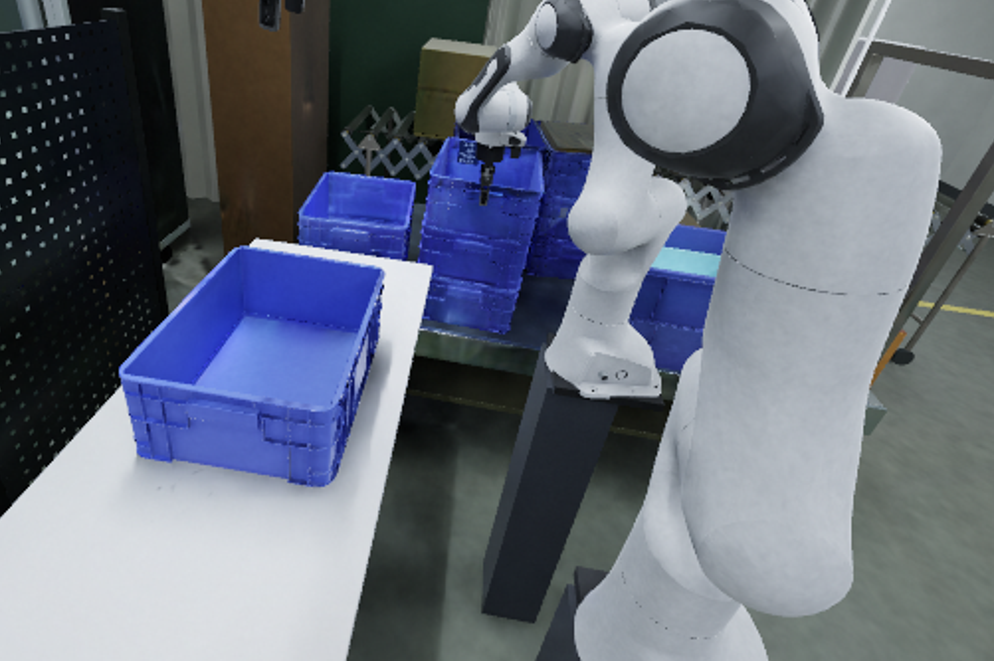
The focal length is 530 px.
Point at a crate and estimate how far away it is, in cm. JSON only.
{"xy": [232, 400], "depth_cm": 73.6}
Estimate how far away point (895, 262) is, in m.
0.319
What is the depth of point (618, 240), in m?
0.811
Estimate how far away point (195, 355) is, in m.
0.954
